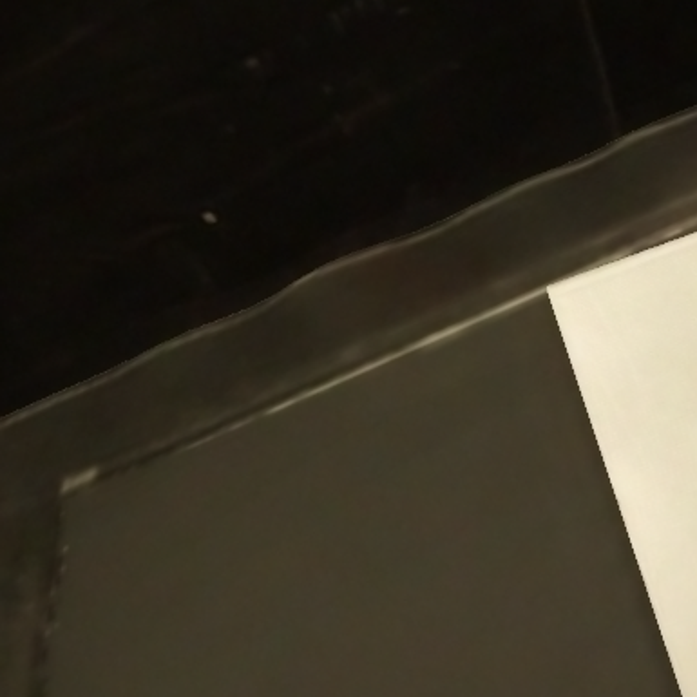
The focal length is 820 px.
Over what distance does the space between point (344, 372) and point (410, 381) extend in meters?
0.034

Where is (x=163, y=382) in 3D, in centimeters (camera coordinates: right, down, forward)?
(-8.6, 1.5, 40.8)

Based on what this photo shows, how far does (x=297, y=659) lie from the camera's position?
292 mm

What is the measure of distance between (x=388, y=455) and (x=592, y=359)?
8.8 centimetres

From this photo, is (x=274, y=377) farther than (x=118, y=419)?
No

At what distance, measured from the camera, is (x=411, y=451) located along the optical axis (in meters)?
0.322

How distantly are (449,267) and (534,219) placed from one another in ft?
0.147

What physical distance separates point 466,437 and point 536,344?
0.048 m

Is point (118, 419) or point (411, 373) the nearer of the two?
point (411, 373)

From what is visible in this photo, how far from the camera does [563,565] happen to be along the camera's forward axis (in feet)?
0.876

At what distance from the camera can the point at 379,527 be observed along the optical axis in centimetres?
30.8

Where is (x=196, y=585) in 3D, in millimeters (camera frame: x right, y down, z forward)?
(-56, 89, 330)

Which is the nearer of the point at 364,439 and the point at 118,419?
the point at 364,439

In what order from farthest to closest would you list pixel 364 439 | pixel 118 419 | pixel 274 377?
pixel 118 419
pixel 274 377
pixel 364 439

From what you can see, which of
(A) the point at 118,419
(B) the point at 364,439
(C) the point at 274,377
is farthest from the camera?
(A) the point at 118,419

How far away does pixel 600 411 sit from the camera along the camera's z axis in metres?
0.288

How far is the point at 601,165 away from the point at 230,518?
8.95 inches

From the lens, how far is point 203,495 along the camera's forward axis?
357 millimetres

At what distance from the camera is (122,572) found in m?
0.351

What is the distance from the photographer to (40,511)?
0.394 meters

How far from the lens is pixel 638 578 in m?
0.253

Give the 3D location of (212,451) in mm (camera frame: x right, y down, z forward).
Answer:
(-57, 44, 370)

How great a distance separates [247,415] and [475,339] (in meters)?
0.107
